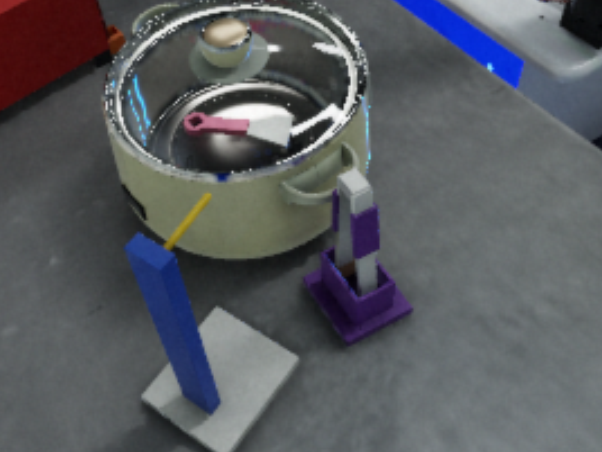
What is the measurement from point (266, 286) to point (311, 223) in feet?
0.25

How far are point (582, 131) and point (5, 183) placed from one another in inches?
43.20

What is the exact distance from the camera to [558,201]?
755 mm

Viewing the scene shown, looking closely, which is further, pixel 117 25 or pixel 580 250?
pixel 117 25

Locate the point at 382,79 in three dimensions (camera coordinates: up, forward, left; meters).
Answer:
(0.163, 0.862, -0.090)

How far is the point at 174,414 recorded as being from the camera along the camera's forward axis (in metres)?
0.63

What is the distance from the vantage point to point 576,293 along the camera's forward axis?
2.286 ft

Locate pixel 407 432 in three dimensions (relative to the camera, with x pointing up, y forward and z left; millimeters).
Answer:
(-165, 628, -84)

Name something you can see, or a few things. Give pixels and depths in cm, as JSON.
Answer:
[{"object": "stand", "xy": [212, 383], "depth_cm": 59.7}, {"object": "holster", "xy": [340, 302], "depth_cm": 68.0}, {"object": "clear glass lid", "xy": [203, 70], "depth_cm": 64.7}]

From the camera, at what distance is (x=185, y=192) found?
633 mm

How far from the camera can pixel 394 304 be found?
682 mm

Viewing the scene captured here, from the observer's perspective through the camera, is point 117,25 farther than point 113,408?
Yes

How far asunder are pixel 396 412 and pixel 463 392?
5.8 cm

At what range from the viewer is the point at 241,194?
629mm

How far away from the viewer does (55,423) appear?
640 millimetres

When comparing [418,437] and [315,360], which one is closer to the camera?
[418,437]

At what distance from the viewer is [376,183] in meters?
0.78

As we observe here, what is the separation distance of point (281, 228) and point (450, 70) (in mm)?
315
